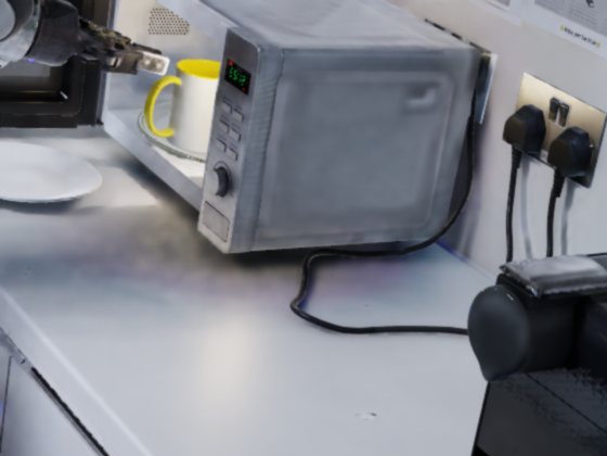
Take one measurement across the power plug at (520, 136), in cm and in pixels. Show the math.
Real size ≈ 5.0 cm
Edges: (505, 142), (546, 128)
Size in pixels = √((546 - 505)² + (142 - 128)²) = 43 px
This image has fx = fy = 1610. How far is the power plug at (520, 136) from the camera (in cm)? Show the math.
Distance = focal length × real size / size in pixels = 1610 × 5.0 / 43 = 187.2 cm
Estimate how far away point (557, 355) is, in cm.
122.5
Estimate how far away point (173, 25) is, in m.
2.109
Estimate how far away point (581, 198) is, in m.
1.757
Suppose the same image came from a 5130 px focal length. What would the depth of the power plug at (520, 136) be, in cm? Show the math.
Distance = focal length × real size / size in pixels = 5130 × 5.0 / 43 = 596.5 cm
